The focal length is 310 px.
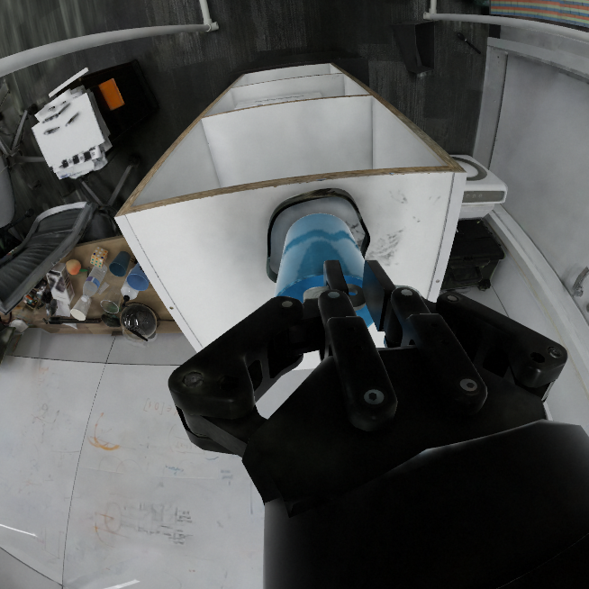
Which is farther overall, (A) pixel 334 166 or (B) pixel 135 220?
(A) pixel 334 166

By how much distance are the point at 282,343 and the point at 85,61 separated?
1.902 meters

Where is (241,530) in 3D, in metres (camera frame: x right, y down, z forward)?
(-0.193, 0.863, 0.896)

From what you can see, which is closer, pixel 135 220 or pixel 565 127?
pixel 135 220

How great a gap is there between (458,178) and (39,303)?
200.5 cm

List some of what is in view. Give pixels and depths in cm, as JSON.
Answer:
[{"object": "glass pot", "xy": [135, 321], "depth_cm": 128.3}, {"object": "water bottle", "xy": [87, 288], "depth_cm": 106.8}]

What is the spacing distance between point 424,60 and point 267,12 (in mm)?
782

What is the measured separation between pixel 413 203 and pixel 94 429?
1599 mm

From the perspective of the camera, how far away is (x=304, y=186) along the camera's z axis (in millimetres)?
232

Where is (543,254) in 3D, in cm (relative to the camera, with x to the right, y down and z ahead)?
(124.4, -18.3, 118.8)

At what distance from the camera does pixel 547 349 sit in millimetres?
80

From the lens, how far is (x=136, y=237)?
26.1cm

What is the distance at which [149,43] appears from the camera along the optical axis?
104.3cm

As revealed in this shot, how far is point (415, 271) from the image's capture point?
302 millimetres

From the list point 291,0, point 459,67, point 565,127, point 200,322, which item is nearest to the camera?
point 200,322

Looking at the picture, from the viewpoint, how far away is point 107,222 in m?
1.251

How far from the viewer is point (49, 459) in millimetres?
1048

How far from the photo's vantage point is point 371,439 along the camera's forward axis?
63 mm
